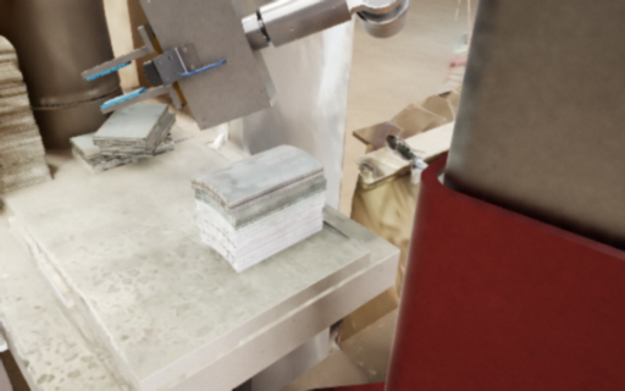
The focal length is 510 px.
Operator: So how far away from us is the point at x=604, y=53 in this picture? Use cm. Roughly is fine.
Robot: 18 cm
Operator: closer one? the point at x=392, y=389 / the point at x=370, y=376
Robot: the point at x=392, y=389
Operator: Estimate the real-world distance between the point at x=617, y=132 and the point at x=132, y=141. Use cm. Roughly is fine.
Robot: 56 cm
Operator: Checking: how far is the point at x=551, y=6 from my camera right now? Use cm. Roughly is fine.
Robot: 18 cm
Operator: camera to the point at x=508, y=306 distance pls
Use cm. Roughly is fine.
Robot: 23 cm
Operator: What's the depth to the point at x=617, y=132? Use cm. Roughly is fine.
Robot: 19 cm
Operator: What distance separates the point at x=392, y=389 from the point at x=370, y=376? Use cm. Roughly is fine.
Robot: 93 cm
Operator: How far away does the point at x=132, y=141 sit from the point where this was shot? Use cm. Roughly is fine.
Robot: 63 cm
